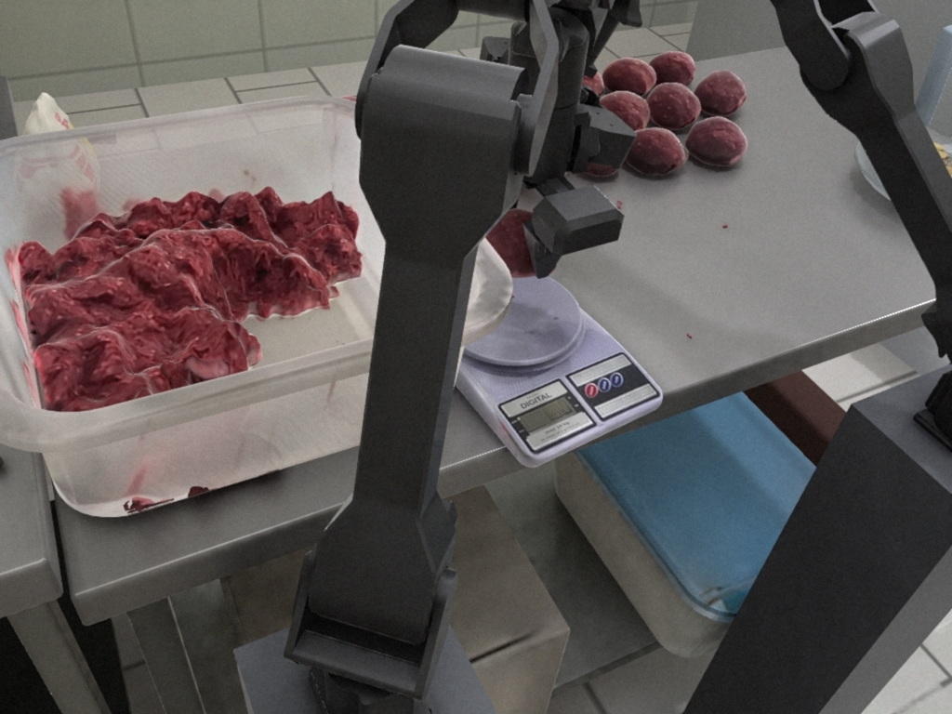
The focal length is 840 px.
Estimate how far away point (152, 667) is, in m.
0.724
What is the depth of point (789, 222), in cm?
100.9
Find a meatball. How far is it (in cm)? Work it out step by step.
Position in the image: (667, 101)
Opposite edges: (654, 88), (690, 124)
Span in the image = √((690 - 654)² + (124 - 88)²) = 51 px
Actual span ≈ 7.2 cm
Distance from the camera = focal length × actual span / span in the image = 840 × 7.2 / 51 = 118.6 cm
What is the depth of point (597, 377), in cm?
75.0
